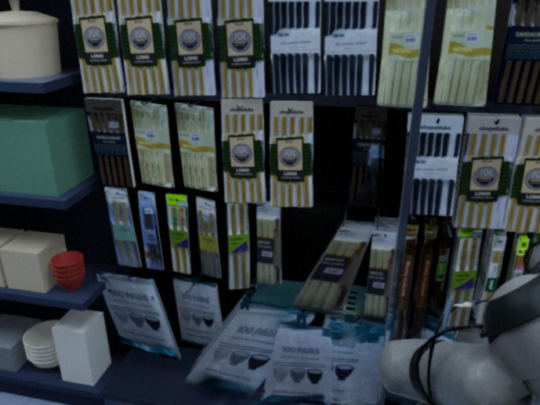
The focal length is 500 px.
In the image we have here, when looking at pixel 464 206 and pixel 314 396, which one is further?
pixel 314 396

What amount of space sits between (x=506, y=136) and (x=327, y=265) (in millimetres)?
601

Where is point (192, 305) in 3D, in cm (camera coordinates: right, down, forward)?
(-28.1, 37.4, 179.7)

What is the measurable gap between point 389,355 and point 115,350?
141.9 centimetres

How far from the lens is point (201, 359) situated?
1.73m

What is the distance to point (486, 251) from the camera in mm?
1394

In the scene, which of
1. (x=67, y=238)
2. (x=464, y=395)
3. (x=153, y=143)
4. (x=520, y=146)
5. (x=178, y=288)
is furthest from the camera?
(x=67, y=238)

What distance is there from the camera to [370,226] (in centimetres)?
145.6

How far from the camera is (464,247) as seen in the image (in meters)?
1.40

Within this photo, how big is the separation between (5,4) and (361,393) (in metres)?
1.72

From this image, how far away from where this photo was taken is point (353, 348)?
5.165ft

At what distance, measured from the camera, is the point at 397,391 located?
2.964 feet

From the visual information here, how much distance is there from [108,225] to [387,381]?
4.225ft

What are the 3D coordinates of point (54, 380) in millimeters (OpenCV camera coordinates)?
(-808, 667, 1855)

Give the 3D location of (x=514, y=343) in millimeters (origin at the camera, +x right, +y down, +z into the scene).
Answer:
(301, 173, 615)

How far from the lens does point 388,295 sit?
59.00 inches

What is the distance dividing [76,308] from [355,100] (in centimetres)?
112.4

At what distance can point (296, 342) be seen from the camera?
5.186 feet

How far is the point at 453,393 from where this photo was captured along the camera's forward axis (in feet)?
2.27

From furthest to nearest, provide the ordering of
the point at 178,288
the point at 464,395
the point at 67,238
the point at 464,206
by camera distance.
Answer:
the point at 67,238, the point at 178,288, the point at 464,206, the point at 464,395

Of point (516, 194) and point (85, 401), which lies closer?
point (516, 194)

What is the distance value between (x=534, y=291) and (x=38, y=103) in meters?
1.66

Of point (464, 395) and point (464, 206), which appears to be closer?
point (464, 395)
